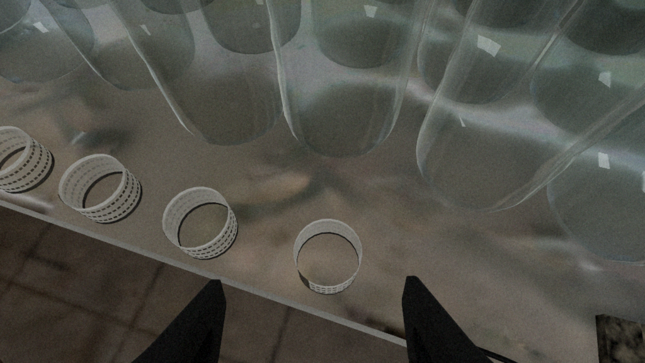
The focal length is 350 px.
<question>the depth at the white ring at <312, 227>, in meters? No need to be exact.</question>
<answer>That's 0.17 meters.</answer>
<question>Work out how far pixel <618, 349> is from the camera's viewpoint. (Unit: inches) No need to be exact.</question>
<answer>Its depth is about 6 inches.</answer>
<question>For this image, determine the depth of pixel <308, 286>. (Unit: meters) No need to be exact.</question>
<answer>Around 0.17 meters.</answer>
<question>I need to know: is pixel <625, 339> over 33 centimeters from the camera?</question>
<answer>no</answer>
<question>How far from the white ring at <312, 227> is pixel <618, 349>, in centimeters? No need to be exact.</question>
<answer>Close to 15 centimeters.</answer>
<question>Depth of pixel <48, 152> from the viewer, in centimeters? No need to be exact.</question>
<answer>It's about 21 centimeters away.</answer>
